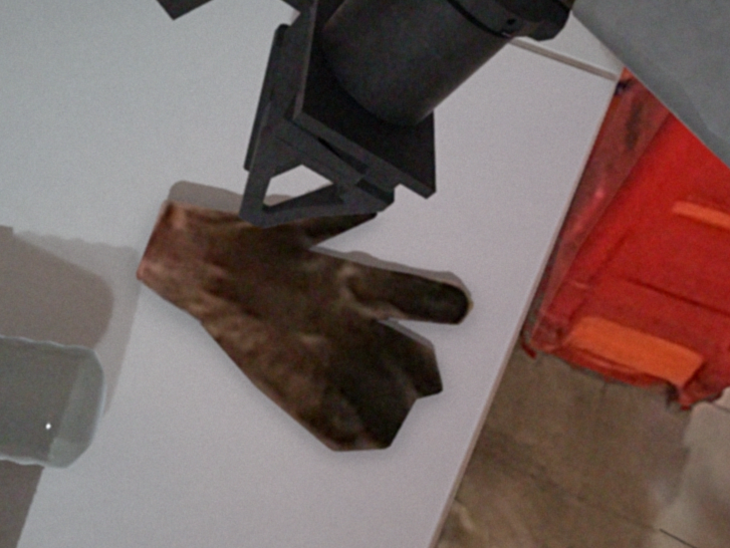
The distance between the lens and the spot at pixel (622,188) is 112.9 centimeters.
The distance between the lens and the dark work glove at (262,301) is 40.0 centimeters.
The distance between the lens and the spot at pixel (397,85) is 27.3 centimeters.
